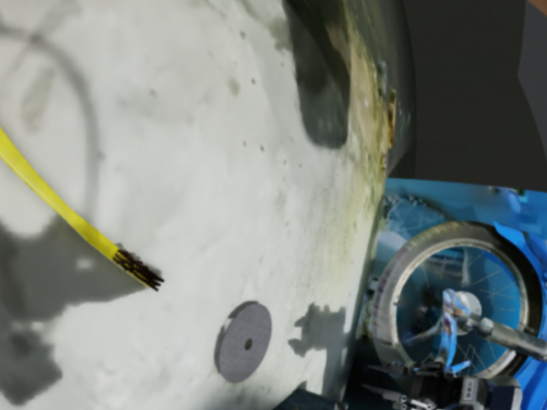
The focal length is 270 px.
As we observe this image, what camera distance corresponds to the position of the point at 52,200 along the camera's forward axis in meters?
0.119

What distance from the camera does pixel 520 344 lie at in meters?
0.408

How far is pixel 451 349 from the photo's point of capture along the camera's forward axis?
512 mm

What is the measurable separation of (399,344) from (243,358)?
0.599 m

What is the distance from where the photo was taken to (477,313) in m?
0.550

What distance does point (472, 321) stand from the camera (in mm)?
521

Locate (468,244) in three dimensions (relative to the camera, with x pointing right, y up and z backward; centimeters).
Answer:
(58.1, -11.0, -65.1)

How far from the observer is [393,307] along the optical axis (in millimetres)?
704

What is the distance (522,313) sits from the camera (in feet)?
1.600

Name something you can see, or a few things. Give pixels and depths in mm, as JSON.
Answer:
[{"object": "blue motorcycle", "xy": [518, 254], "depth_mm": 537}, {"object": "yellow brush", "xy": [125, 262], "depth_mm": 154}, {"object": "grey grinding disc", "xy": [235, 356], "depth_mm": 268}]

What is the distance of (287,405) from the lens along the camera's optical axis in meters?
0.381

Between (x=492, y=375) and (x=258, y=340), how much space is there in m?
0.718

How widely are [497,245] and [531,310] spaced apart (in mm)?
230

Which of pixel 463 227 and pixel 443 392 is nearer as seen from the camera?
pixel 443 392

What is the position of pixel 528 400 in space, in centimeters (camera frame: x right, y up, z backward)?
(70.0, -52.8, -34.8)

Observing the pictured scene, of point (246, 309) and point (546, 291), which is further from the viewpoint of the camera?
point (546, 291)

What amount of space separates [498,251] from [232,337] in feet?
2.547
